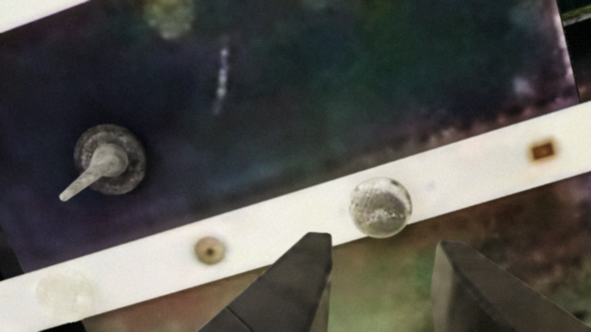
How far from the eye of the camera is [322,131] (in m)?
0.162

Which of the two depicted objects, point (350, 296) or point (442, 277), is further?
point (350, 296)

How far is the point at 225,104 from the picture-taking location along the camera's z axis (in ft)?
0.531

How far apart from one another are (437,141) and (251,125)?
0.046 m

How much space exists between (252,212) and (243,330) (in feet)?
0.309

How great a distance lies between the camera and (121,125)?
0.165m

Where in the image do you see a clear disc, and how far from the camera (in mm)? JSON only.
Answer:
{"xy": [375, 217], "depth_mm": 157}

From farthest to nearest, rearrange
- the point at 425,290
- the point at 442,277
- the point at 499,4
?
the point at 425,290 → the point at 499,4 → the point at 442,277

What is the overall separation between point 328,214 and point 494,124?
4.6 cm

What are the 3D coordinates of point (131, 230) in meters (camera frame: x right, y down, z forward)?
(-0.043, 0.017, 0.173)

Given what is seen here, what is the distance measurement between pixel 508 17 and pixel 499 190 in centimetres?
4.1

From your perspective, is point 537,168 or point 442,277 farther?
point 537,168

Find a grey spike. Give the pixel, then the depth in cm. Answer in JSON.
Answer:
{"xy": [111, 168], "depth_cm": 15.8}

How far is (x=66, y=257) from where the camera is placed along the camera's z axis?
0.580 ft

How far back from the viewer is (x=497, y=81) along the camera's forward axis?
156 mm

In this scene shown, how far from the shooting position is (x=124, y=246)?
17.1 cm

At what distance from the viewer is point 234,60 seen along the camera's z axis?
159 millimetres

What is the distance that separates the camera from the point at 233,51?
6.22 inches

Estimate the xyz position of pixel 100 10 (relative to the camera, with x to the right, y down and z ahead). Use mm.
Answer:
(-46, -37, 157)
